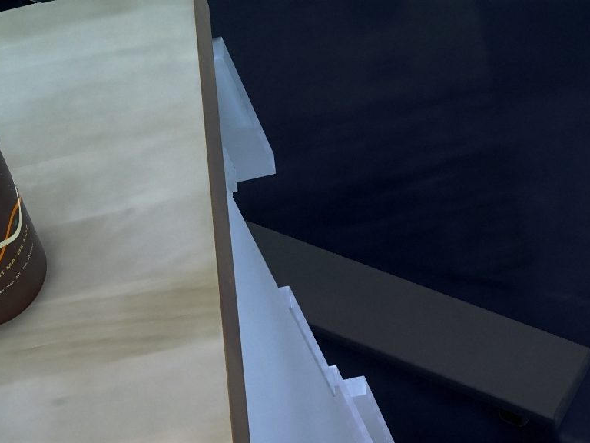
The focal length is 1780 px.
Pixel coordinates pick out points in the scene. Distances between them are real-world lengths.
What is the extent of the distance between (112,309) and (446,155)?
110.2 cm

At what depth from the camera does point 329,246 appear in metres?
1.91

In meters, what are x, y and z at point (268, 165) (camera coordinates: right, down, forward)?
(-0.019, -0.040, 1.287)

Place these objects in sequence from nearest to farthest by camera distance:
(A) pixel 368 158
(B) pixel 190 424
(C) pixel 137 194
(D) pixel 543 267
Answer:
(B) pixel 190 424, (C) pixel 137 194, (D) pixel 543 267, (A) pixel 368 158

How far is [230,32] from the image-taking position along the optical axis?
209.7 centimetres

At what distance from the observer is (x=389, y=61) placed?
2.02 m

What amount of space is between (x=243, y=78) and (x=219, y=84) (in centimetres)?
85.4

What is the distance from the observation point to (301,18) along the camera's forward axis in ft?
6.83

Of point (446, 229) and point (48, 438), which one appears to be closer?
point (48, 438)

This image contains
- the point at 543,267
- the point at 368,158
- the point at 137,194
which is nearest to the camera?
the point at 137,194

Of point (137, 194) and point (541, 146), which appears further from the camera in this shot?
point (541, 146)

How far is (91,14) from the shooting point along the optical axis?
3.181 ft

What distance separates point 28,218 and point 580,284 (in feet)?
3.41

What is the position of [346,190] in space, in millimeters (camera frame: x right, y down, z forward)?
(56, -34, 1939)

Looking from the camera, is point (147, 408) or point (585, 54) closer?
point (147, 408)

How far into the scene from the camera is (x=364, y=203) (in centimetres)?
192.4

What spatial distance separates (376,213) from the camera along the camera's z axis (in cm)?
191.3

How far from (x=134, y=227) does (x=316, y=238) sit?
1.03 m

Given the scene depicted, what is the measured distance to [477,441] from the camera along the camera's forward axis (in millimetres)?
1744

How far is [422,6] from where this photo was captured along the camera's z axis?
6.720 feet

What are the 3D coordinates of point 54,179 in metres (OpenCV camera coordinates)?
(-0.124, -0.022, 0.915)

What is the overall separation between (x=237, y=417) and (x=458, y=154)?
112.8 centimetres

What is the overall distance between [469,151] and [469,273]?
0.500 ft
